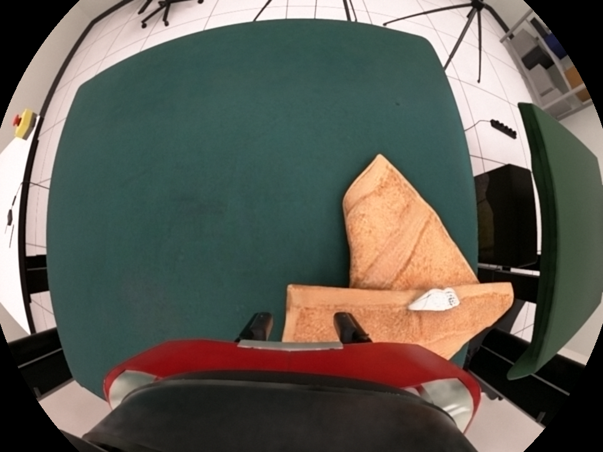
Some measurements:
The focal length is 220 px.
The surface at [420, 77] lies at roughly 9.2 inches from the camera.
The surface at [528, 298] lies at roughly 14.7 inches from the camera.
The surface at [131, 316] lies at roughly 8.5 inches from the camera.
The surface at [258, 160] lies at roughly 8.9 inches from the camera.
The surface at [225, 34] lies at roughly 9.4 inches from the camera.
